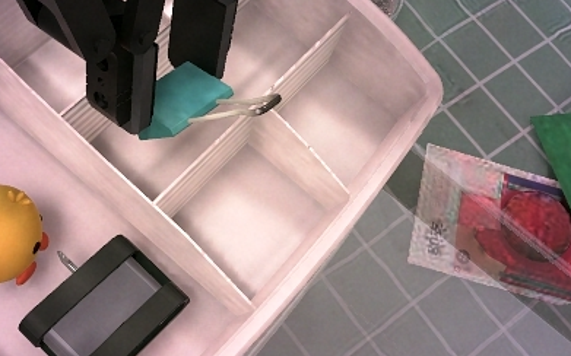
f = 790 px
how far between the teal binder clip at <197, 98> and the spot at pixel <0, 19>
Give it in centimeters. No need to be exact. It comes to 8 cm.
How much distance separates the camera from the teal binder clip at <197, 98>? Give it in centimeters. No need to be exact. I'd estimate 28 cm.
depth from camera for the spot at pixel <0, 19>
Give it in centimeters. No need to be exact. Looks like 29 cm.
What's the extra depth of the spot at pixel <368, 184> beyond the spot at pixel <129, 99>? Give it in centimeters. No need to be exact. My estimate is 5 cm.
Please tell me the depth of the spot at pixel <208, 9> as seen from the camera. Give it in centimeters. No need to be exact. It's about 27 cm away.
